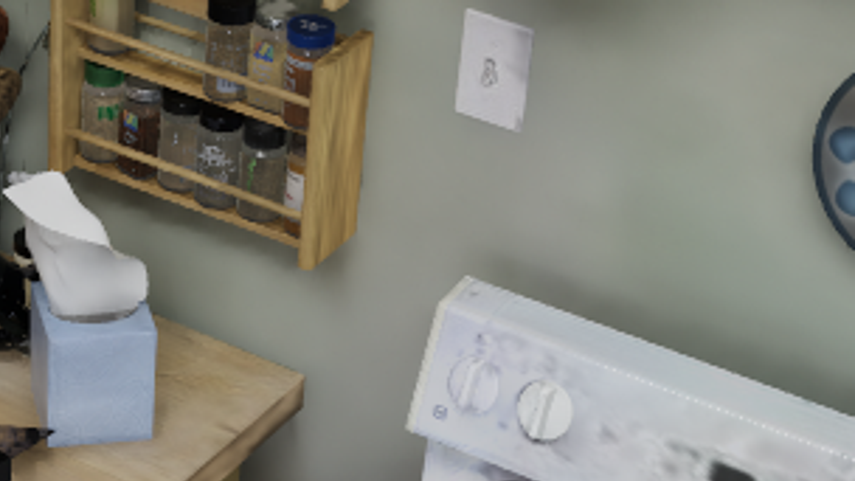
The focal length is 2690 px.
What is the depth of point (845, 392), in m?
2.513
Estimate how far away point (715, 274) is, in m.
2.534
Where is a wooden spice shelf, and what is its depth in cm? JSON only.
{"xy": [68, 52], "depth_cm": 275.6}
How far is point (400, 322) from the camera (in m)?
2.782
